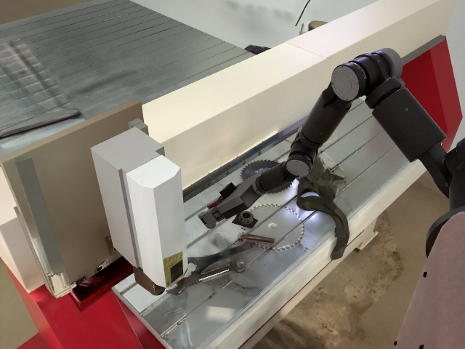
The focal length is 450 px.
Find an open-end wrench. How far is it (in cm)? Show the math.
Position in the image: (189, 281)
Opposite edges: (175, 286), (238, 264)
Apparent size = √((238 − 175)² + (286 − 264)²) = 67 px
Real size ≈ 19.0 cm
Depth = focal length × real size ÷ apparent size = 450 × 19.0 ÷ 67 = 127.6 cm
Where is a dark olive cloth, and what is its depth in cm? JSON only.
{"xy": [318, 174], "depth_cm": 152.8}
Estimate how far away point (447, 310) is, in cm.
45.0
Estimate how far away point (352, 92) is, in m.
0.869
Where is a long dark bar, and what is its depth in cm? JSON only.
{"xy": [28, 129], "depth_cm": 177.5}
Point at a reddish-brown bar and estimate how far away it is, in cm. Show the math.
Position in the image: (269, 241)
Opposite edges: (240, 236), (274, 241)
Apparent size = √((274 − 240)² + (241 − 236)²) = 34 px
Real size ≈ 10.2 cm
Depth = focal length × real size ÷ apparent size = 450 × 10.2 ÷ 34 = 135.0 cm
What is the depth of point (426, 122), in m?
0.835
